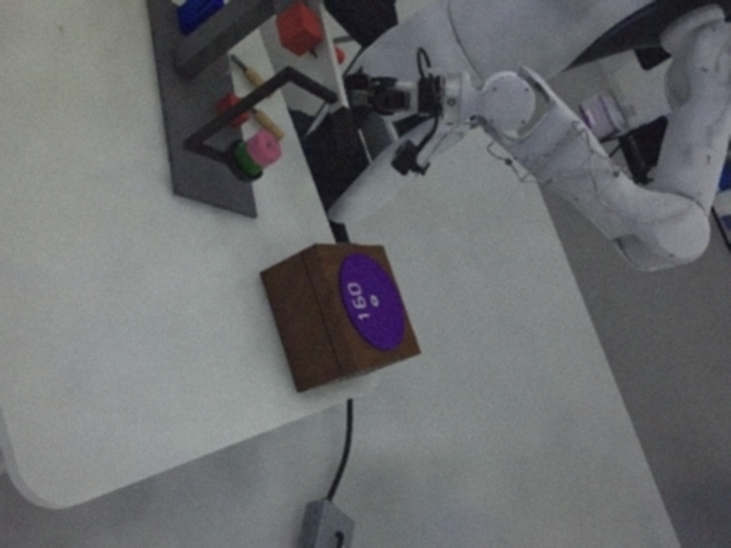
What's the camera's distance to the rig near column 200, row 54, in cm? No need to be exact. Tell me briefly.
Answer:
That's 90cm.
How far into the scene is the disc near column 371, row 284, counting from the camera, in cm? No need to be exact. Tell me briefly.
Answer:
The camera is 93cm from the disc near column 371, row 284.
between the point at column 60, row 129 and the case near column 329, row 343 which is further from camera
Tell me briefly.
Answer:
Looks like the case near column 329, row 343.
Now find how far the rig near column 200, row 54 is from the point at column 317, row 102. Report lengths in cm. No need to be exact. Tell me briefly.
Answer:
Roughly 190cm.
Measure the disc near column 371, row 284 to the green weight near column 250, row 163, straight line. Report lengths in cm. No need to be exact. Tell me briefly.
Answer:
It's about 23cm.
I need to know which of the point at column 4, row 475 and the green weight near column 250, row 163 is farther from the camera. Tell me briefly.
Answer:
The point at column 4, row 475 lies farther out.
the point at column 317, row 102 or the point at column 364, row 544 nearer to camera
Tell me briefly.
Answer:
The closer one is the point at column 364, row 544.
